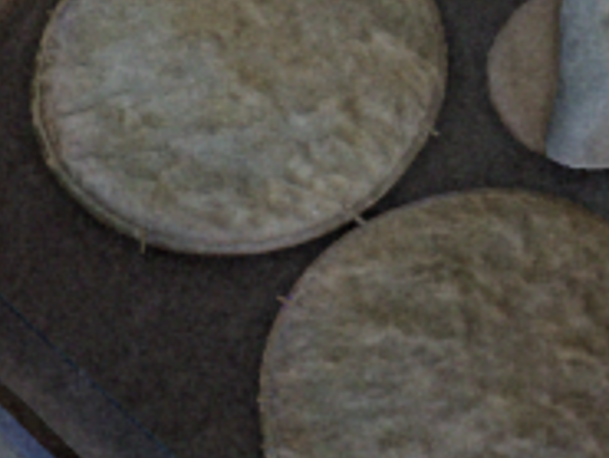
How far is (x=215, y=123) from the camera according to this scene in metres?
1.108

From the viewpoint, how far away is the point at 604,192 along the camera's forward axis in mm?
1068

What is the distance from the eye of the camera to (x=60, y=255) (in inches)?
43.32

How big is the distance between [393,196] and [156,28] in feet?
0.709

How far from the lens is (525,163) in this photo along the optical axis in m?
1.085

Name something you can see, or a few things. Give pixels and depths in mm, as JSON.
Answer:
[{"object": "large cheese topped round", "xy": [521, 324], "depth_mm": 1021}]

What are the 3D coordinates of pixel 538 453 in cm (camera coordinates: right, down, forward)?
(14.5, 13.8, 98.3)

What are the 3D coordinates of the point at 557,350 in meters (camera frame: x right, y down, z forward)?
(0.162, 0.078, 1.009)

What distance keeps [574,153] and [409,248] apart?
13.0cm

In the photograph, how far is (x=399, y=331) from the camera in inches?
40.49

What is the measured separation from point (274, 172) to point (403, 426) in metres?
0.200

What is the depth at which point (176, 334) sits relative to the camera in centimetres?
106.5

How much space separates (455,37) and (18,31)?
0.324 meters

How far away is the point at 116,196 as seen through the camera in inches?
43.05

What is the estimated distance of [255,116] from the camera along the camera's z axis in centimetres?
110.6
